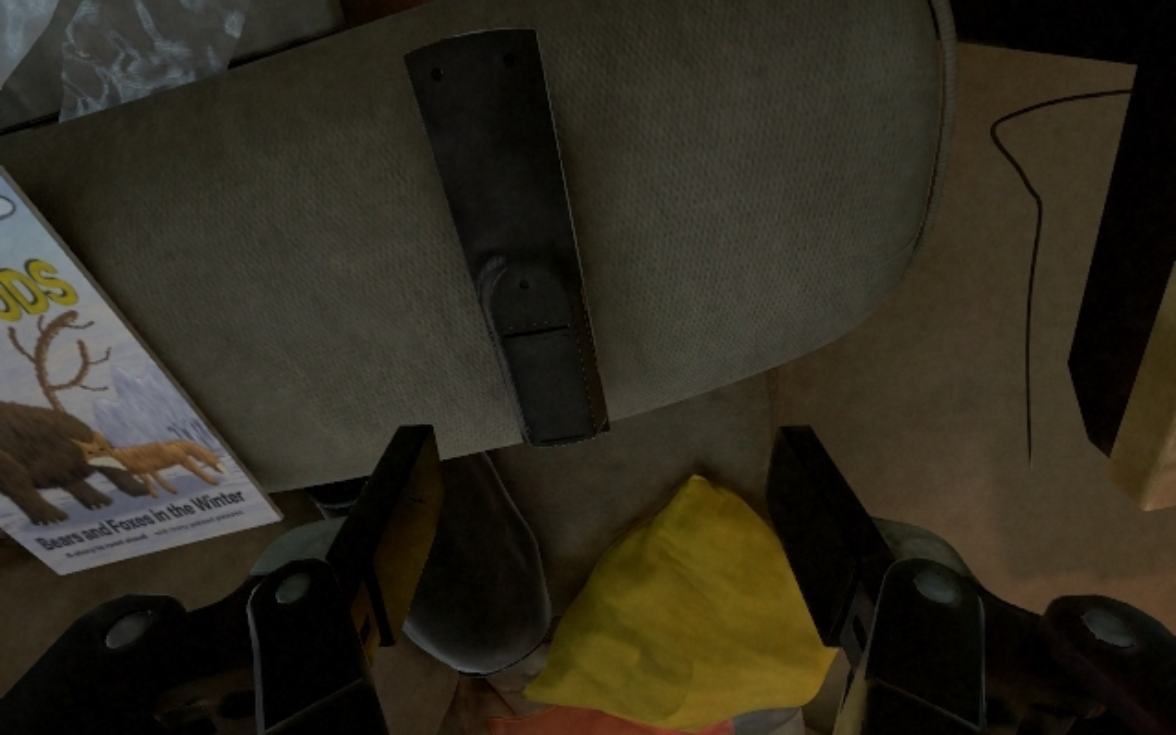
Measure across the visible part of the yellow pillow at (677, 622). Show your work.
True span: about 34.4 cm
Edge pixels: (591, 575), (814, 696)
Span in the image = sqrt((814 - 591)^2 + (696 - 575)^2) = 254 px
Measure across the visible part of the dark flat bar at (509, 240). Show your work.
True span: about 5.0 cm
Edge pixels: (463, 255), (572, 221)
Span in the image = sqrt((572 - 463)^2 + (255 - 221)^2) = 114 px
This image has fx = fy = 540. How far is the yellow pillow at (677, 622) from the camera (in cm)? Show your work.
Distance from the camera = focal length * true span / span in the image = 540 * 34.4 / 254 = 73.1 cm
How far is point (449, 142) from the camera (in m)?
0.210
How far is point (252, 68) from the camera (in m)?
0.263
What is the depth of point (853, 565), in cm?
8.1
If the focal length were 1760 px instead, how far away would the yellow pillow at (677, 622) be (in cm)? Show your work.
Distance from the camera = focal length * true span / span in the image = 1760 * 34.4 / 254 = 238.4 cm
